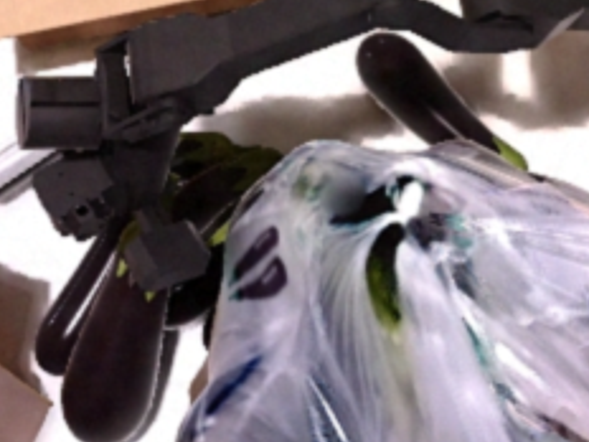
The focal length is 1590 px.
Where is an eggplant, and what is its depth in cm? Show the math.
Location: (95, 402)
Opposite edges: (84, 324), (159, 349)
Size in the image = √((159 − 84)² + (349 − 324)²) = 79 px
Real size ≈ 7.2 cm
Distance from the camera = focal length × real size / size in the image = 1590 × 7.2 / 79 = 144.9 cm
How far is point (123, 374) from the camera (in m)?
1.419
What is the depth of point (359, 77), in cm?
158.2
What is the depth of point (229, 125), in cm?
159.5
